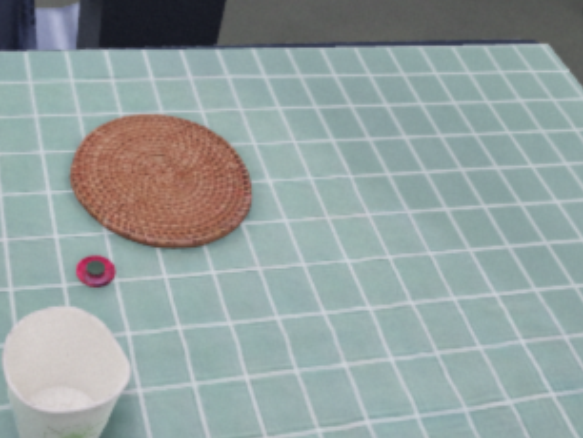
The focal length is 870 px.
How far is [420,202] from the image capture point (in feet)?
2.574

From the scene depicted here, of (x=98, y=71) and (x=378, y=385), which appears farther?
(x=98, y=71)

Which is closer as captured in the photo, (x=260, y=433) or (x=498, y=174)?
(x=260, y=433)

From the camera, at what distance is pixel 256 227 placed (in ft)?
2.353

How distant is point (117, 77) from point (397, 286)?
325mm

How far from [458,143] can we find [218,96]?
0.234 m

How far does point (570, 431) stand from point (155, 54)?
49.4 cm

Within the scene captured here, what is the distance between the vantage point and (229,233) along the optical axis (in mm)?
701

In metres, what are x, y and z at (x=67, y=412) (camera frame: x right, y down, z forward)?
(-0.124, 0.107, 0.478)

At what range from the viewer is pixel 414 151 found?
0.832m

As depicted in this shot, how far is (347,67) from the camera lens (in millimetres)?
902

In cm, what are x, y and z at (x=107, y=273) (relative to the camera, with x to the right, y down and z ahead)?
(-13.7, 4.1, 64.4)

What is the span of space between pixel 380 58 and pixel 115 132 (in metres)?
0.319

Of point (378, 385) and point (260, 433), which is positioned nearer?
point (260, 433)

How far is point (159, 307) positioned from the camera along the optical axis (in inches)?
25.09

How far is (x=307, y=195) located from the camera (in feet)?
2.486

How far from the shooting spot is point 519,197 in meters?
0.821
